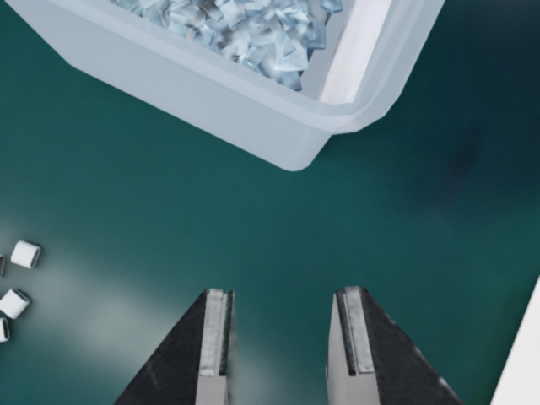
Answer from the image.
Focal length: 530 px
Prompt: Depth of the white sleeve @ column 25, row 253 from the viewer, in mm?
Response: 245 mm

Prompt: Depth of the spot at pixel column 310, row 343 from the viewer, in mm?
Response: 249 mm

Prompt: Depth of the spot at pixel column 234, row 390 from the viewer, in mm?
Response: 117 mm

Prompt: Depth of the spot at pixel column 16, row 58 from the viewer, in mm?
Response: 265 mm

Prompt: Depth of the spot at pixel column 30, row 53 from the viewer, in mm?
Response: 265 mm

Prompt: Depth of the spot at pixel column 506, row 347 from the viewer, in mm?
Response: 250 mm

